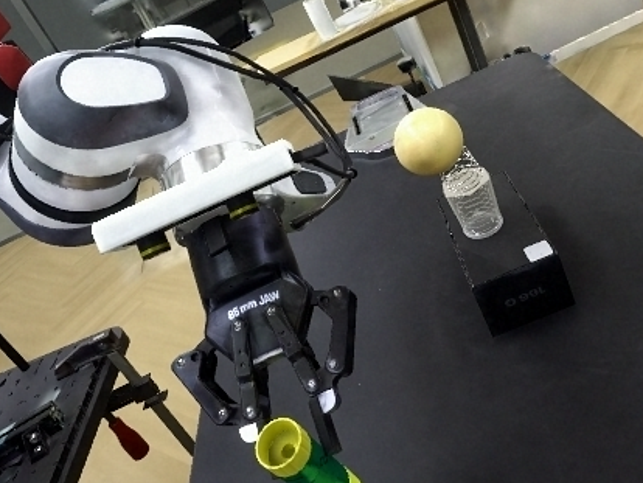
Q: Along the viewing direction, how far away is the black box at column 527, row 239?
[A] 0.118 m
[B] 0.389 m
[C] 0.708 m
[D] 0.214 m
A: C
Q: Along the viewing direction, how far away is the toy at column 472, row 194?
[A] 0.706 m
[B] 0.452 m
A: A
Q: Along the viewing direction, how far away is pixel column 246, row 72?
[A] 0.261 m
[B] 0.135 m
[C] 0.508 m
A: C
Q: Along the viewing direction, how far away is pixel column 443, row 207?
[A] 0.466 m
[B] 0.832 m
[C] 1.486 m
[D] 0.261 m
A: B
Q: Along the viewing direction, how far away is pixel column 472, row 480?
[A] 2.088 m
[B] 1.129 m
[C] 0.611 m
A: C
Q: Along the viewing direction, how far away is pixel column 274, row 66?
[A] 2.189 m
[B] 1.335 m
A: A
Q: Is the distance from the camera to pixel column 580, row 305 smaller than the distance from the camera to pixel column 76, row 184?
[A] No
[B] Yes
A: A
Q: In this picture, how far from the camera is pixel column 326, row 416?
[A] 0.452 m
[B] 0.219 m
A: A
